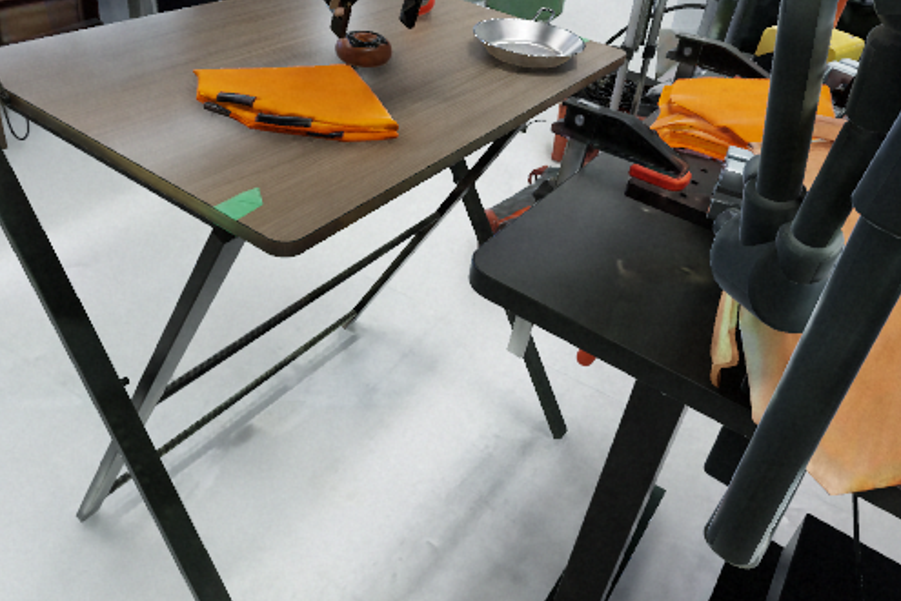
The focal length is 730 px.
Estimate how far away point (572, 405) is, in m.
1.388
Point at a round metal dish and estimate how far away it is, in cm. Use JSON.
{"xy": [521, 39], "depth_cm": 93.6}
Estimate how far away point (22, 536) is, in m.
1.050
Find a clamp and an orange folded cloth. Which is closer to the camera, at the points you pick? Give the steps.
Clamp: at (634, 135), depth: about 52.2 cm
Orange folded cloth: at (263, 108), depth: about 65.3 cm
Comparison: 52.2 < 65.3
Answer: clamp
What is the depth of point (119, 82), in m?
0.701
